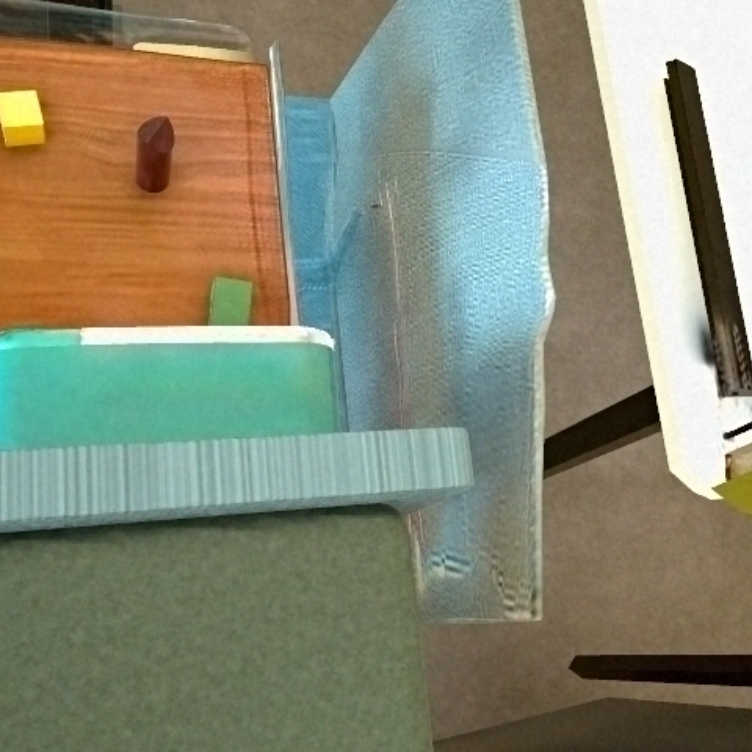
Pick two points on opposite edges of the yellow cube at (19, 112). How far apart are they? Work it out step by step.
True size ~ 4.1 cm
Edge pixels: (15, 90), (26, 145)
Apparent size = sqrt((26 - 15)**2 + (145 - 90)**2) = 56 px
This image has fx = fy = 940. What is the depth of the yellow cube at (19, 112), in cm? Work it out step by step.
Distance = focal length * true size / apparent size = 940 * 4.1 / 56 = 68.8 cm
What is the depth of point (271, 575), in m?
0.416
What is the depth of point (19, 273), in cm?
70.6
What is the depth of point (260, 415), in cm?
58.6
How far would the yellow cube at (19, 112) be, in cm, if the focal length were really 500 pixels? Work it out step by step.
Distance = focal length * true size / apparent size = 500 * 4.1 / 56 = 36.6 cm
